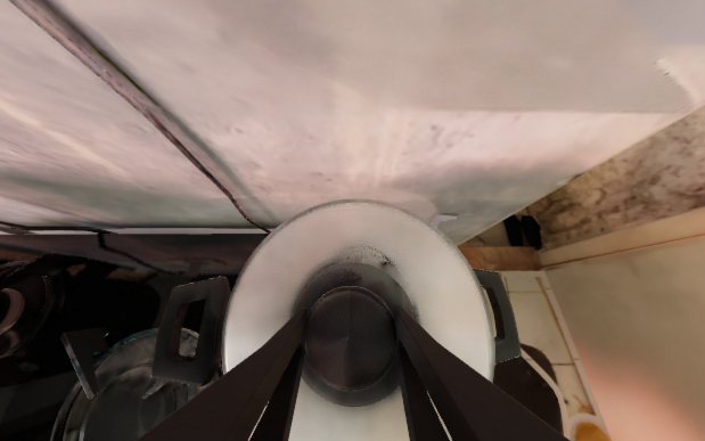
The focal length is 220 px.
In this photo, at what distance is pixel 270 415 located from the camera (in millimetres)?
79

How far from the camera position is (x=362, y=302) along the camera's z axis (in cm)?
10.1

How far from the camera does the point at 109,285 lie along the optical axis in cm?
33.6

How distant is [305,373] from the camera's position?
0.11 meters

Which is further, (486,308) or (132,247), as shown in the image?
(132,247)

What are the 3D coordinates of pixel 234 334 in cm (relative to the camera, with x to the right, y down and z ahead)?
(-7.0, 6.9, 12.9)

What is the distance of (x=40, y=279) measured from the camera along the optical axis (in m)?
0.33

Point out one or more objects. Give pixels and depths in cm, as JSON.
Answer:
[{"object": "burner grate", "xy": [90, 337], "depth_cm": 28.5}, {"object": "pot", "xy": [208, 346], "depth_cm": 16.9}, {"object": "thin cable", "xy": [30, 8], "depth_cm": 10.4}]

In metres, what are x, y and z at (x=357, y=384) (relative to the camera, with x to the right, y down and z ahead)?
(0.002, 0.070, 0.091)

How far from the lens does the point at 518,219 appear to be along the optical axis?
137.5 centimetres

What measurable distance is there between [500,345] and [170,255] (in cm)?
45.2

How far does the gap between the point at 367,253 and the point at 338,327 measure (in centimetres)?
4.8

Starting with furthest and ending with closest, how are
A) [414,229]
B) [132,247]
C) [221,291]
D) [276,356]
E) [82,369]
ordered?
1. [132,247]
2. [82,369]
3. [221,291]
4. [414,229]
5. [276,356]

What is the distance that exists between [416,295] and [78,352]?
405 mm

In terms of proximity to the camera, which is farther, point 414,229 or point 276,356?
point 414,229

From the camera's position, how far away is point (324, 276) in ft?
0.41

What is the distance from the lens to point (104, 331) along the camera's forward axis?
1.003 ft

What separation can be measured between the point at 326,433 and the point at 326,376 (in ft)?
0.14
